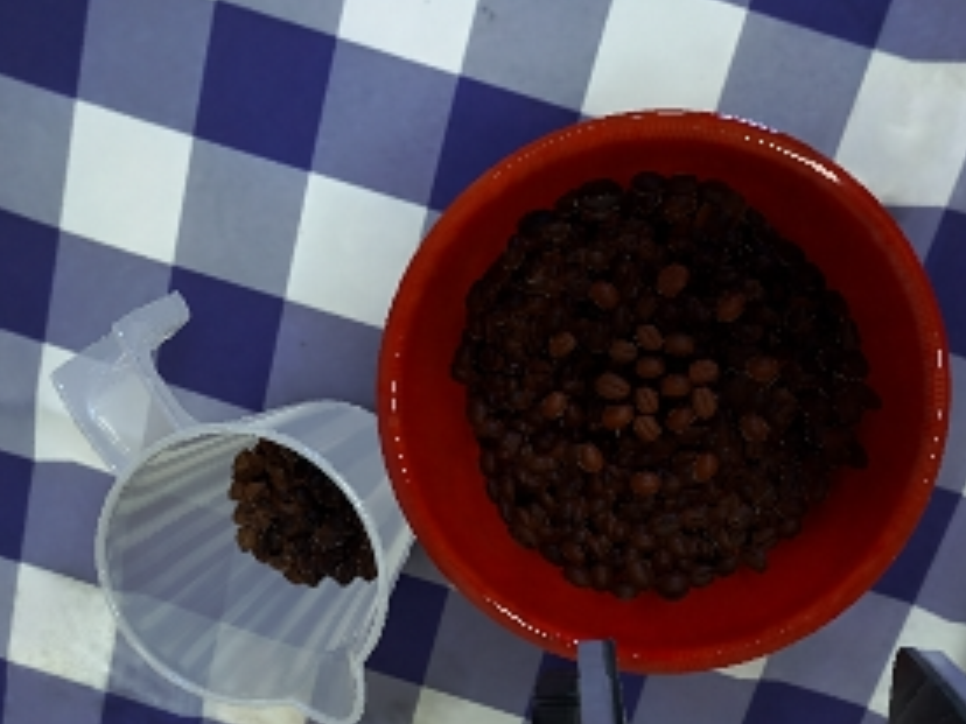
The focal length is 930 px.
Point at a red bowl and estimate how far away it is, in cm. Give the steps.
Location: (813, 596)
Opposite edges: (462, 594), (867, 188)
Apparent size = sqrt((867 - 462)**2 + (594 - 188)**2) = 573 px
True size ~ 16.2 cm
Distance = focal length * true size / apparent size = 930 * 16.2 / 573 = 26.3 cm
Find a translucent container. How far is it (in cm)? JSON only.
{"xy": [180, 575], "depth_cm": 29.4}
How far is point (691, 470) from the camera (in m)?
0.309
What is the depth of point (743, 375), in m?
0.300
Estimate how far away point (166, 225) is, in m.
0.320
